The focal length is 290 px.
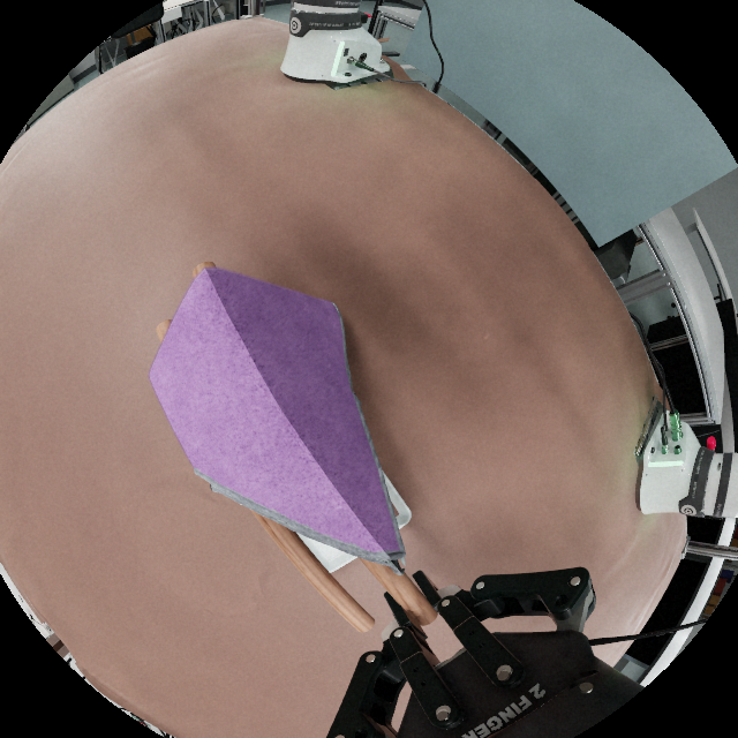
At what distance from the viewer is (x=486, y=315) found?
32.0 cm

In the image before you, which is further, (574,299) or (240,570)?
(574,299)

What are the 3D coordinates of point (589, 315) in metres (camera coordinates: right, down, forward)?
(0.356, -0.086, 0.369)

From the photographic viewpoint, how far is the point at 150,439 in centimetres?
22.3

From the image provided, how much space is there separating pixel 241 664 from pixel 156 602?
0.409 feet

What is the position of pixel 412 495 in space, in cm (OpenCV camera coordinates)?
(4.3, 12.5, 26.7)

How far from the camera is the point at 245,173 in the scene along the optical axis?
0.936 feet

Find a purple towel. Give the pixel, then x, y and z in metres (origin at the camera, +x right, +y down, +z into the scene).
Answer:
(242, 352), at (-0.052, -0.007, 0.113)

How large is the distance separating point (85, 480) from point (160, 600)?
157 millimetres

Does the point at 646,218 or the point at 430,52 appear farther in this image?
the point at 430,52

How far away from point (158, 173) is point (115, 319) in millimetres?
218

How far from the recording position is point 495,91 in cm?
65.9

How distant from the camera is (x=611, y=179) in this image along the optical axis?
582 mm

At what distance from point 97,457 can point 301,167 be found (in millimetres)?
417

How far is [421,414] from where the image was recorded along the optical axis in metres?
0.28

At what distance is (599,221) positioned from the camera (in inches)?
28.87

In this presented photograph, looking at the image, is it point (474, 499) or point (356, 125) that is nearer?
point (474, 499)

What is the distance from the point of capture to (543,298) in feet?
1.14
